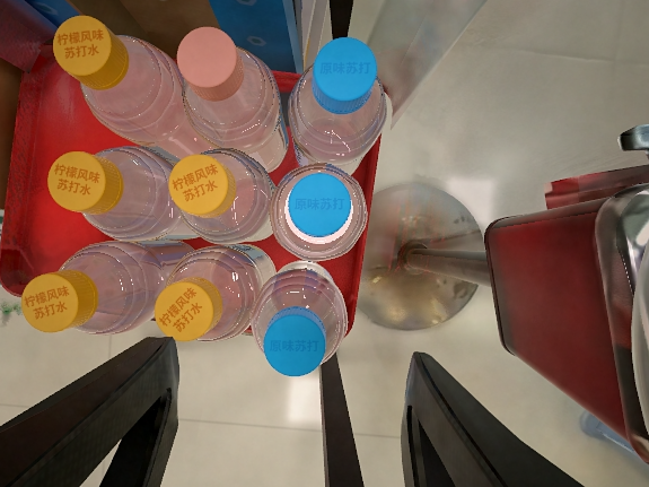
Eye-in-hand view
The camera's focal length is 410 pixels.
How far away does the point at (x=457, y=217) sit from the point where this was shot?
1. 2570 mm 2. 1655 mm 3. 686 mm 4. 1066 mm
4

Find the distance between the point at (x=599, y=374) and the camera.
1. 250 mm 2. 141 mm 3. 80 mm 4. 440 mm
1

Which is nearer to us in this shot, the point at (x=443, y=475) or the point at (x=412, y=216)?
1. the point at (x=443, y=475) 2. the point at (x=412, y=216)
1

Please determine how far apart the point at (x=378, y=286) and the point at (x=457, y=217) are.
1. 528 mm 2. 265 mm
2

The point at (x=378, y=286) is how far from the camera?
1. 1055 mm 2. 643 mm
1

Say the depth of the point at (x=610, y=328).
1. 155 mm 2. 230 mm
2

